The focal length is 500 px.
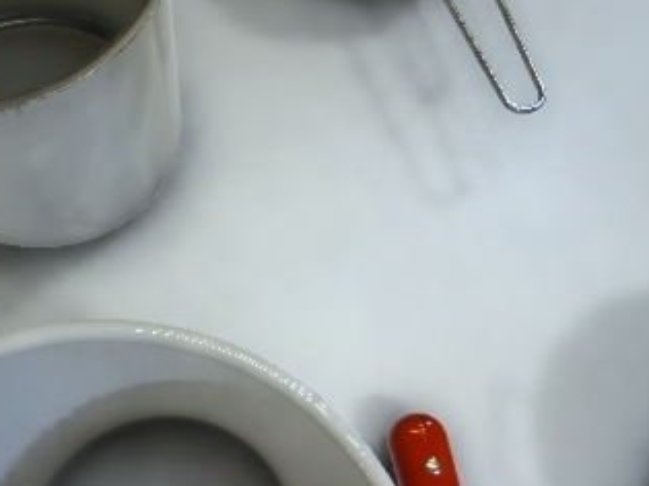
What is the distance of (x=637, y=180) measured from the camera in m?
0.221

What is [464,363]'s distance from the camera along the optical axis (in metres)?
0.172

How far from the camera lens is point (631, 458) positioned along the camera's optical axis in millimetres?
170

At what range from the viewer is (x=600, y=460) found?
6.59 inches

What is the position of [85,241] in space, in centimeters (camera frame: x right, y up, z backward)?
(-8.0, -0.3, -16.1)

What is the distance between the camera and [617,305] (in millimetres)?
195

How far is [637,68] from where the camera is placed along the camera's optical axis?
245 mm

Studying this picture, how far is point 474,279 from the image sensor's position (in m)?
0.187

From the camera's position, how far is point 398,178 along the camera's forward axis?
19.8 centimetres

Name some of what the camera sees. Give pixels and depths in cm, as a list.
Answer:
- tall silver pot [44, 52]: 18.7 cm

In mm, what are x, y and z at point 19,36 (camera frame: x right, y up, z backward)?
(-108, 65, -188)
